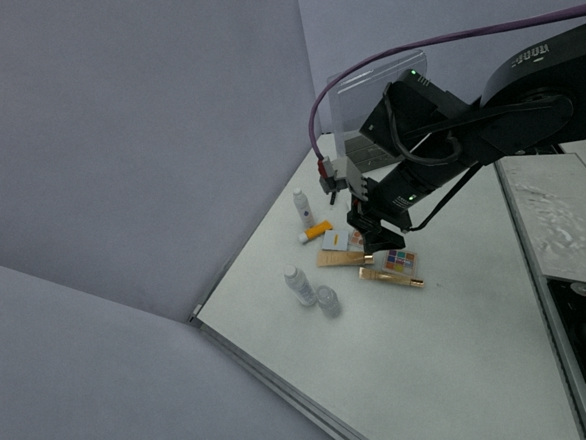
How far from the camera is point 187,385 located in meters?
0.22

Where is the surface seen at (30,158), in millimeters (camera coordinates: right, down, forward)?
(-404, -94, 264)

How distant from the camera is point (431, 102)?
0.544 feet

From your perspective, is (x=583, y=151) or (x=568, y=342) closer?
(x=568, y=342)

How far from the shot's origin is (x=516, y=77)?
0.12 metres

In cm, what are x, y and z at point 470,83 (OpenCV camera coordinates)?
(72.9, -55.9, 70.8)

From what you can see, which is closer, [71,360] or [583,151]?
[71,360]

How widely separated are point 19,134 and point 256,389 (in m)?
0.57

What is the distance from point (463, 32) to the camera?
0.17 metres

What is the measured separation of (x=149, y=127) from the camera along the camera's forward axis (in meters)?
0.38

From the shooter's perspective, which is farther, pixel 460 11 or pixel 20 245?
pixel 460 11

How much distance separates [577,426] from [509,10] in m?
1.06

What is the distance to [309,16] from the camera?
2.518ft

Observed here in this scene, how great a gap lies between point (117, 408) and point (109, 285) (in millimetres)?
331

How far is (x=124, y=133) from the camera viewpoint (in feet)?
1.14

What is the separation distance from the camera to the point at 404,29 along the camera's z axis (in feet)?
2.23

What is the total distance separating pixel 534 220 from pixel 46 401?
774 mm
